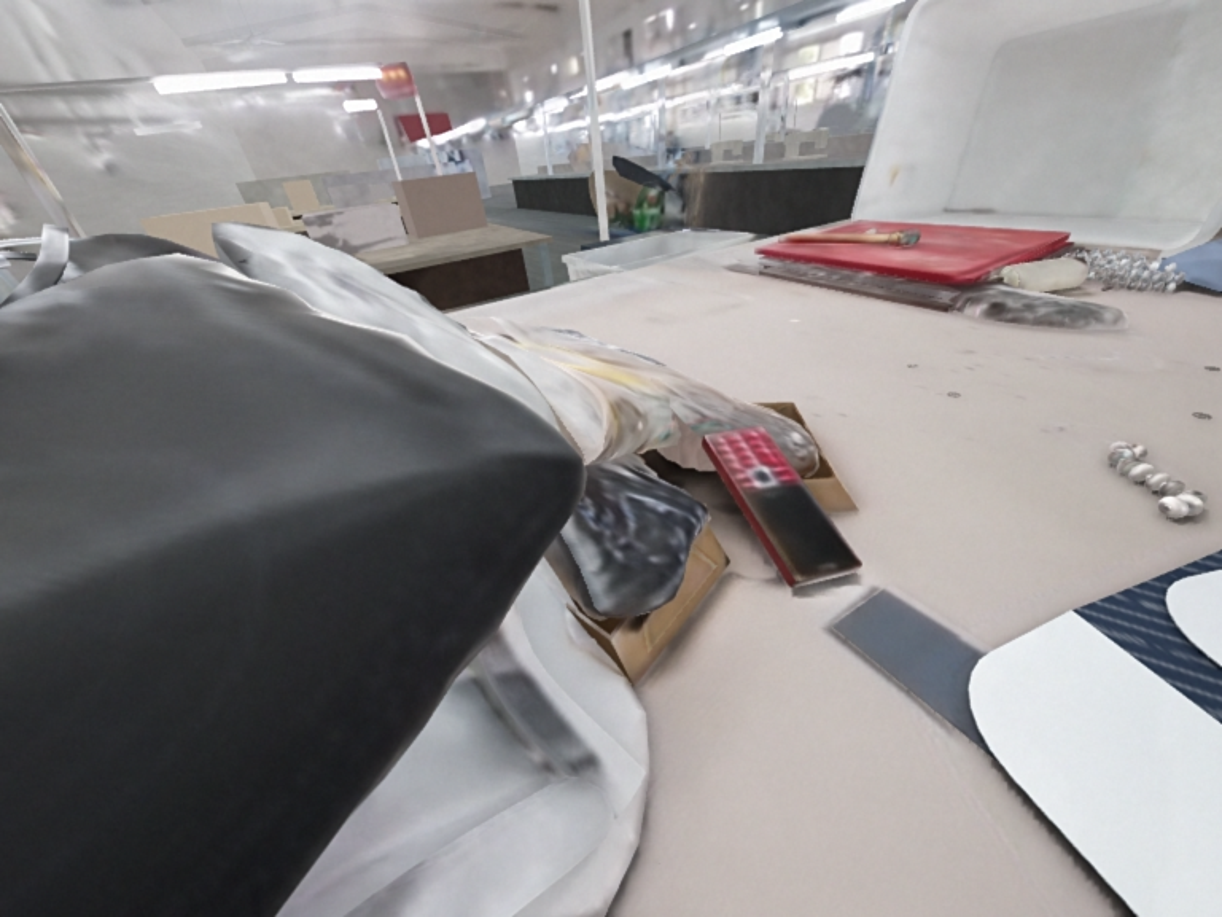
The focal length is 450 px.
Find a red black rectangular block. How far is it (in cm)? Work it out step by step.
Location: (777, 518)
Edges: (723, 431), (828, 579)
Apparent size = √((828 − 723)² + (579 − 431)²) = 181 px
Actual size ≈ 13.8 cm
Distance from the camera = focal length × actual size / apparent size = 450 × 13.8 / 181 = 34.3 cm
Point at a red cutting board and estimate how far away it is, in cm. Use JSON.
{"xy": [928, 255], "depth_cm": 86.6}
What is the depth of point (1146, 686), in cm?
23.8
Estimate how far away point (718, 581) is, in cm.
33.3
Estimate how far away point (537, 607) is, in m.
0.276
